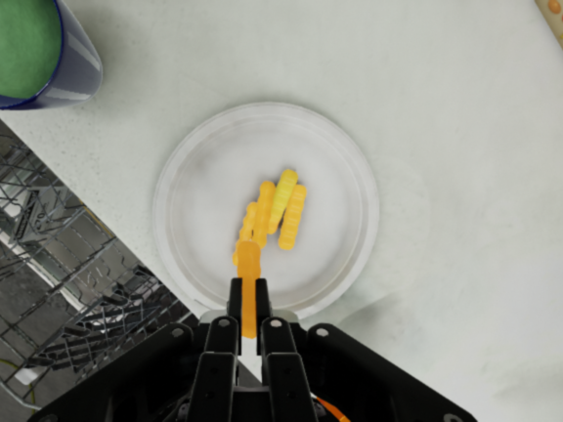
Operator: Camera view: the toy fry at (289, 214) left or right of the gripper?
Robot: right
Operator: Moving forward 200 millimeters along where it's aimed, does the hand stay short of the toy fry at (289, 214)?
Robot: nope
